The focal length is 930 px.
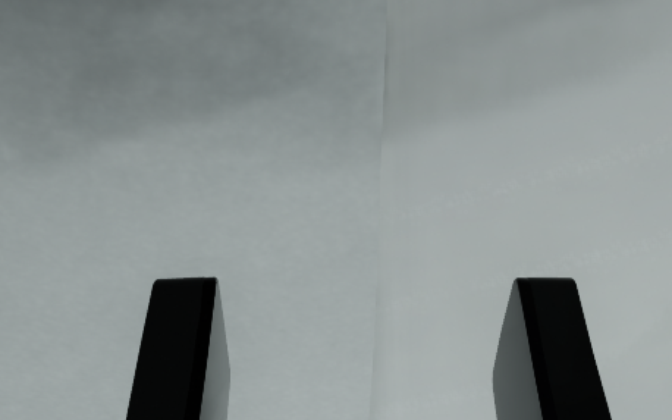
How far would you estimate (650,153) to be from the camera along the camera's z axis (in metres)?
0.135

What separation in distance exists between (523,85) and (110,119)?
0.057 meters

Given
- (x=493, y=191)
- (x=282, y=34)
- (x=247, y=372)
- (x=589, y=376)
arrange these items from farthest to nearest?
(x=247, y=372) → (x=493, y=191) → (x=282, y=34) → (x=589, y=376)

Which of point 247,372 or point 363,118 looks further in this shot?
point 247,372

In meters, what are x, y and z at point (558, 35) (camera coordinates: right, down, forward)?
(0.029, -0.023, 0.120)

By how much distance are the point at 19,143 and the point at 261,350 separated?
5.8cm

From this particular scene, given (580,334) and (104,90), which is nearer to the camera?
(580,334)

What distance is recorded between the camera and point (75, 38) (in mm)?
118

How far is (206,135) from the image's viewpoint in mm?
131

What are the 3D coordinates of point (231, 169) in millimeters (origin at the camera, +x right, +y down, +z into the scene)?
(-15, -6, 135)

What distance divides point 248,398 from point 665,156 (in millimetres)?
87

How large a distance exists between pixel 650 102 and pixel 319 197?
4.9 cm

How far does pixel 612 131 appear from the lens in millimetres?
132

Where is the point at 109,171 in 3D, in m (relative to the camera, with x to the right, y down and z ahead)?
(-0.033, -0.006, 0.136)

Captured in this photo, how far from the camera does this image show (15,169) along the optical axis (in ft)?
0.443

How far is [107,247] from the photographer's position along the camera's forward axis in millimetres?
147

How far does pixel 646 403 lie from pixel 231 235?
0.094 metres

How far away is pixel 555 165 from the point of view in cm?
13.7

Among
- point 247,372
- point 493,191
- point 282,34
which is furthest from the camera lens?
point 247,372

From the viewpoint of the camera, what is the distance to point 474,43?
121 millimetres

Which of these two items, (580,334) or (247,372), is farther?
(247,372)

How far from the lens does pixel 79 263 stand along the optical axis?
15.0 centimetres

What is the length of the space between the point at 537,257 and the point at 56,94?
80mm
